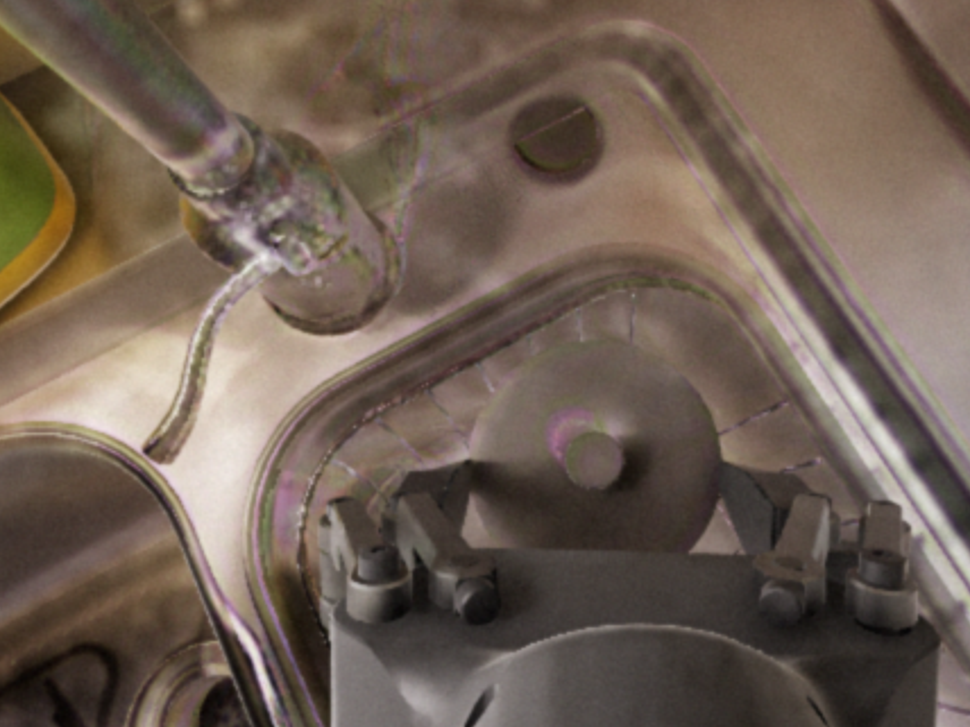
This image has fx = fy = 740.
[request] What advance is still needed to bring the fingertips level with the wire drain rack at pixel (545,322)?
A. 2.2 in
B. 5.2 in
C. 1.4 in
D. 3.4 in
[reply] A
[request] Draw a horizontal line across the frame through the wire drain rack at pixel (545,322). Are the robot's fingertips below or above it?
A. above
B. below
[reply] B
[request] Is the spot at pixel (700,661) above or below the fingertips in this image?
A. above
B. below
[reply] B
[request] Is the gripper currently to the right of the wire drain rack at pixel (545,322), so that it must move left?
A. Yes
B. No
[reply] A
